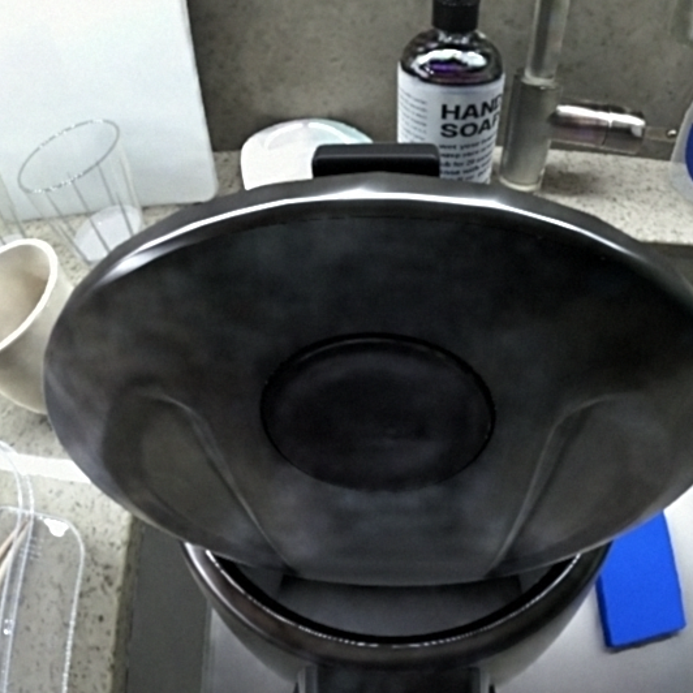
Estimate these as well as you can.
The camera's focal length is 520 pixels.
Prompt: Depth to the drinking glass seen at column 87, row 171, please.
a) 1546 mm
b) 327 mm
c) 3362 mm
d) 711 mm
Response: b)

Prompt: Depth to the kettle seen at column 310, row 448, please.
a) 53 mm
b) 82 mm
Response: a)

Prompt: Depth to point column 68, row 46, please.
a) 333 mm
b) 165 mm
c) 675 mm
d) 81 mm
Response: a)

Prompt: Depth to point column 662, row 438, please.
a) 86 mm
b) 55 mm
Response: b)

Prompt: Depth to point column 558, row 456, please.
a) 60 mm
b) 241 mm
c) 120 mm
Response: a)

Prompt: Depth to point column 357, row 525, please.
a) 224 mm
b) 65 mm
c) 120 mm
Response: b)

